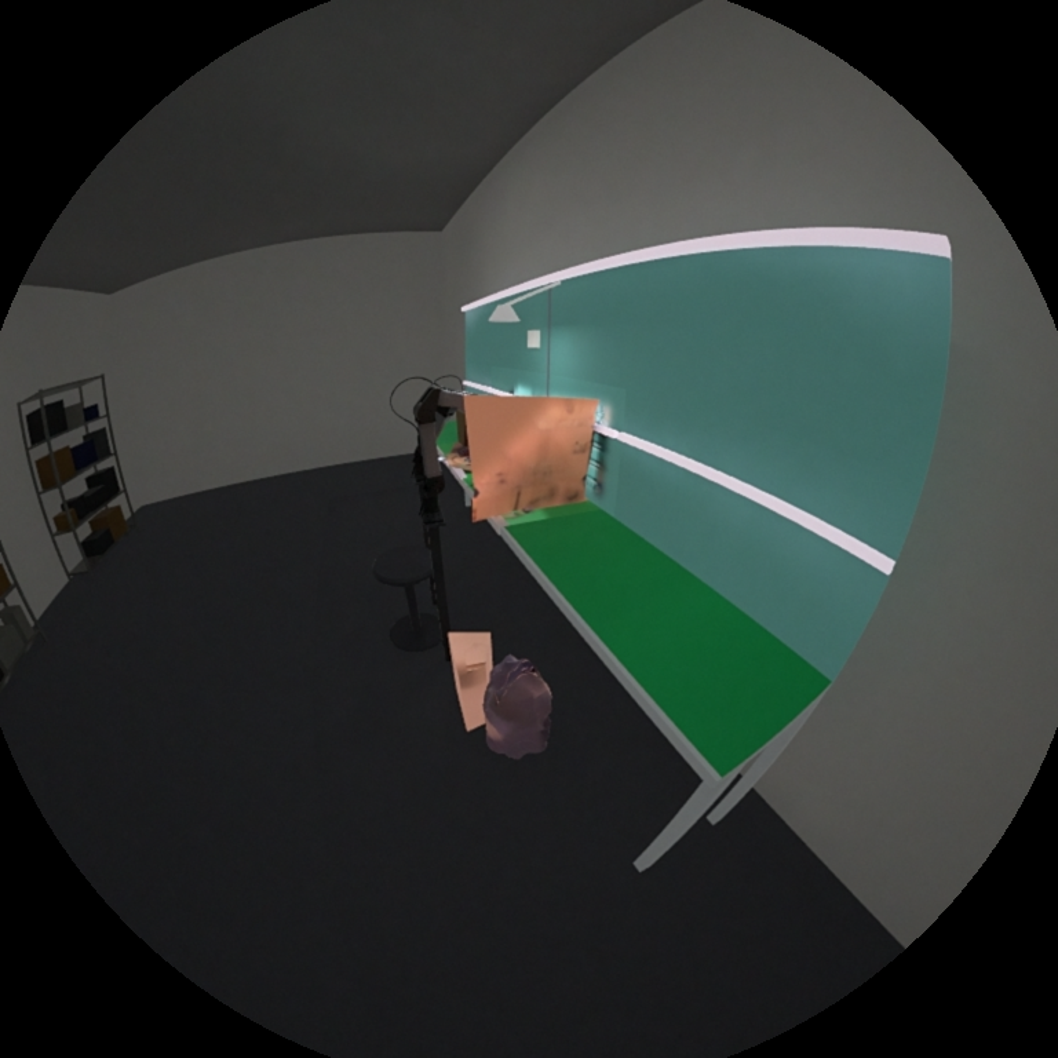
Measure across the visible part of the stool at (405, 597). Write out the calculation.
Physical size ≈ 51.5 cm
Edge pixels: (399, 546), (413, 651)
Size in pixels = sqrt((413 - 399)^2 + (651 - 546)^2) = 106 px
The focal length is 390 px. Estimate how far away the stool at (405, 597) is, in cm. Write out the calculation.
Depth = focal length * physical size / size in pixels = 390 * 51.5 / 106 = 189.5 cm
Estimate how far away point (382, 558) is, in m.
1.73
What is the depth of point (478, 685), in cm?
131.9
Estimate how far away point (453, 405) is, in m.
1.27
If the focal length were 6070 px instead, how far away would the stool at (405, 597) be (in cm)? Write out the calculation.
Depth = focal length * physical size / size in pixels = 6070 * 51.5 / 106 = 2949.1 cm
